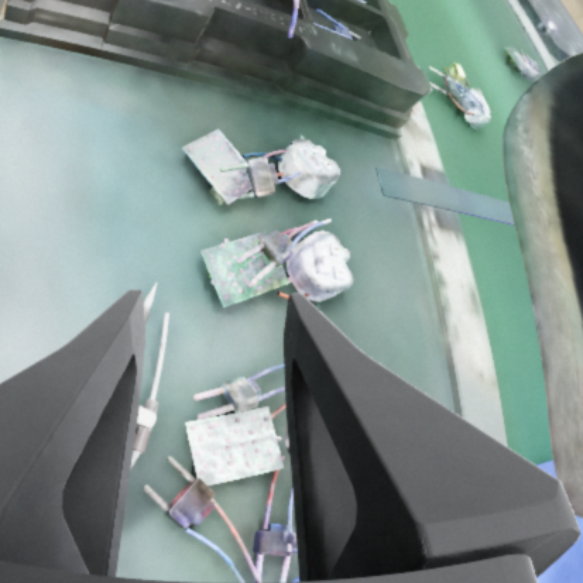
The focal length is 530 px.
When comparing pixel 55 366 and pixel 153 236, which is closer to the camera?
pixel 55 366

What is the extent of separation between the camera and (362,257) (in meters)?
0.376

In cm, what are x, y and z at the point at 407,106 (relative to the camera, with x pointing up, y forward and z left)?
(15.3, 42.9, -10.2)

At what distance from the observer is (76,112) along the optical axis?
29.1cm

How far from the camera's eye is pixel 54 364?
72 millimetres

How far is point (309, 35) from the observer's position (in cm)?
36.3

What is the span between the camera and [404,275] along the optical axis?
0.394 m

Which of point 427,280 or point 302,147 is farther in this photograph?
point 427,280

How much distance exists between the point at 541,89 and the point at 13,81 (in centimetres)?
28.7

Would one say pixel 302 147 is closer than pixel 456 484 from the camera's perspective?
No

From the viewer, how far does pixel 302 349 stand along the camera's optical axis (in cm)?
9.8

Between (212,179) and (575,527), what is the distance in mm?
290

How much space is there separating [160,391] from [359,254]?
17.8 centimetres

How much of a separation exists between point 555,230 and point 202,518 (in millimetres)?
204

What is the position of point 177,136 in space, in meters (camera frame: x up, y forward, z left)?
(0.100, 0.326, 0.073)

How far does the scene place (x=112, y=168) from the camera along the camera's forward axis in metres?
0.292

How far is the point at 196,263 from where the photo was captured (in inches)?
11.86

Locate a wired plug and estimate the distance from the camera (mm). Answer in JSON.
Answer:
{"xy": [275, 545], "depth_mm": 258}
